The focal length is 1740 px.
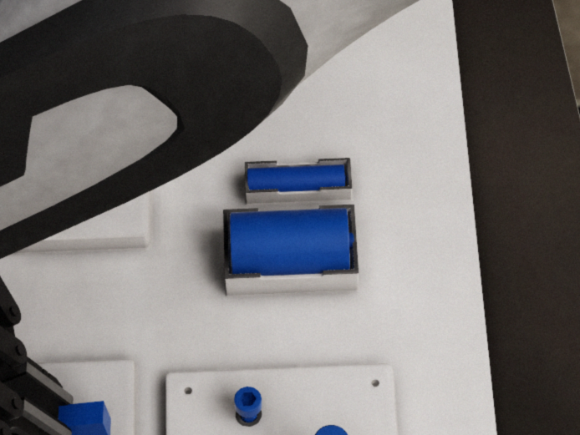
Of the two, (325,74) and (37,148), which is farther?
(325,74)

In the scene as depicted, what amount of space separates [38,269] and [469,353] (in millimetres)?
220

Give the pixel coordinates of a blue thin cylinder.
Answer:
(306, 183)

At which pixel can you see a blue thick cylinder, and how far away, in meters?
(251, 250), 0.848 meters

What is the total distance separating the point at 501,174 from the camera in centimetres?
90.9

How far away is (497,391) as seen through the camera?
0.85 m

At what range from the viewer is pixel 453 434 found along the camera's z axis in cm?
83.2

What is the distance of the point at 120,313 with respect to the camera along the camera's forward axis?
2.839ft

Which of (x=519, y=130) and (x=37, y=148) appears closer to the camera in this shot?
(x=37, y=148)

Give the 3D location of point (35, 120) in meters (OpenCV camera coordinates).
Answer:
(-0.065, -0.025, 0.442)

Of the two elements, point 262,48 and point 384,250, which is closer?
point 262,48

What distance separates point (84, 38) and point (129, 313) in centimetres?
45.0

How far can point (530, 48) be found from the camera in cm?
94.7

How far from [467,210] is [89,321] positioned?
200 mm

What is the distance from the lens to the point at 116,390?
0.84m

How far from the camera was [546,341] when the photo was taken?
86.3 centimetres

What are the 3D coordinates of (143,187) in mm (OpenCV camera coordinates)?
(-39, -8, 467)

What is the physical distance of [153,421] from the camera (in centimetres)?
83.7

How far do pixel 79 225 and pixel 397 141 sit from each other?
172 mm
